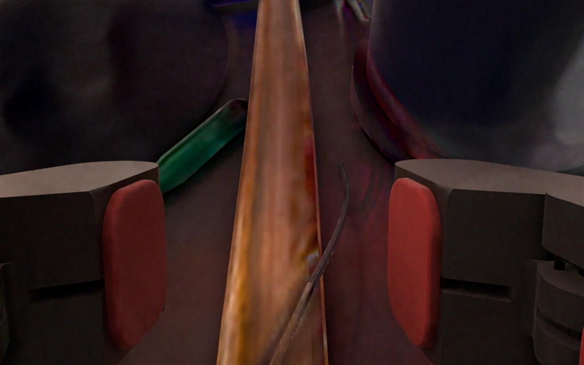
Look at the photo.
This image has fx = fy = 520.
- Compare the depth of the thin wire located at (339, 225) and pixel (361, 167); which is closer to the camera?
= thin wire located at (339, 225)
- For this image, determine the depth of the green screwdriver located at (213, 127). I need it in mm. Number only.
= 214
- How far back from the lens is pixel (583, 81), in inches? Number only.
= 6.3
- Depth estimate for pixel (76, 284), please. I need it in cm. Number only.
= 10.6
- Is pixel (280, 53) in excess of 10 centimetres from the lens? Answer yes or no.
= yes
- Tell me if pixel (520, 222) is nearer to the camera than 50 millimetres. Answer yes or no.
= no
